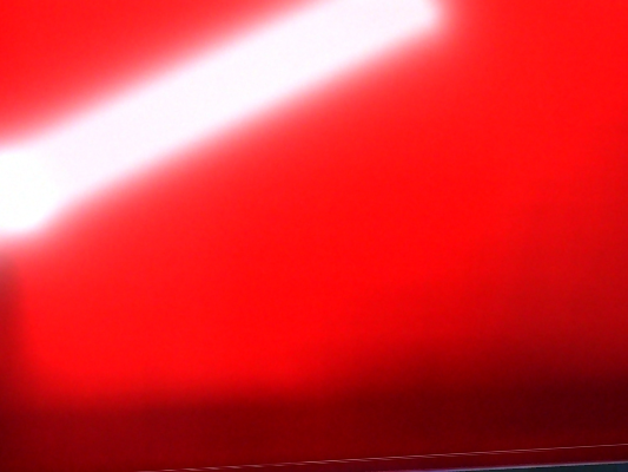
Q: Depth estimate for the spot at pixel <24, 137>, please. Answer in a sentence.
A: It's 0.033 meters away.
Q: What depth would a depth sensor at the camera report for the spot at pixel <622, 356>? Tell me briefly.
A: 0.033 meters or so.
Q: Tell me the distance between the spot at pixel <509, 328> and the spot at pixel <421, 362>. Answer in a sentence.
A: They're about 0.004 meters apart.
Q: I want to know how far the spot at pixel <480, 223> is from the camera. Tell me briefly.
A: 0.033 meters, roughly.
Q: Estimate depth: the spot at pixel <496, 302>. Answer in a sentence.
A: Its depth is about 0.033 meters.
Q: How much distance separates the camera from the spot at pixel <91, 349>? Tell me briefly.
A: 0.033 meters from the camera.
